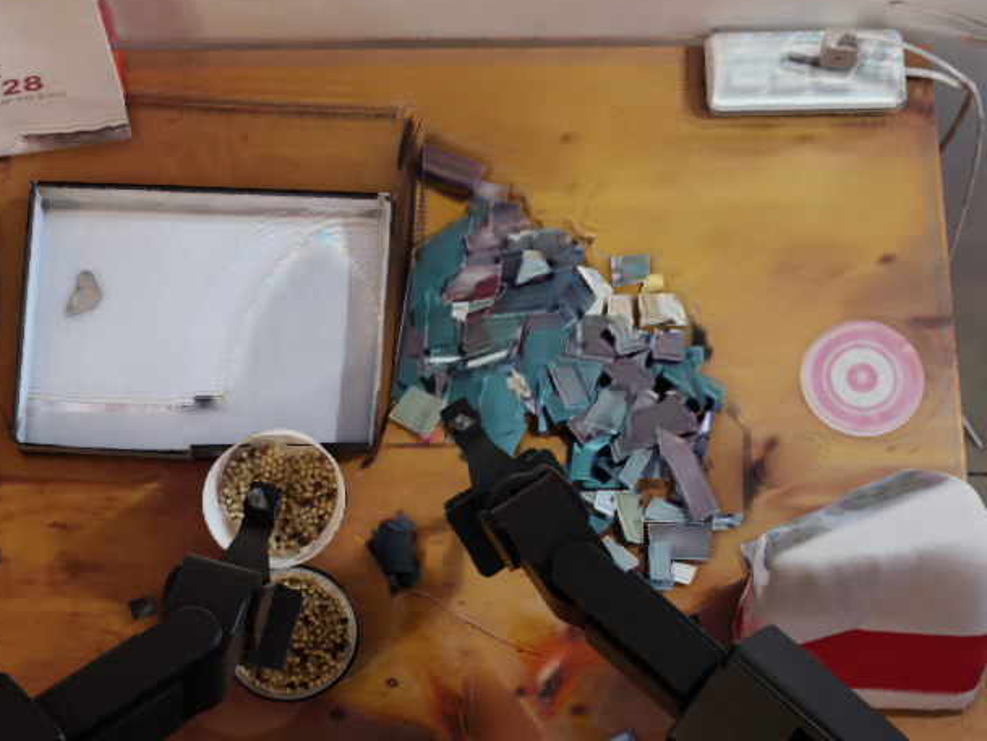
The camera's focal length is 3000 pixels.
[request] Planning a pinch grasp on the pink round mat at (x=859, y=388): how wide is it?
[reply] 0.3 feet.
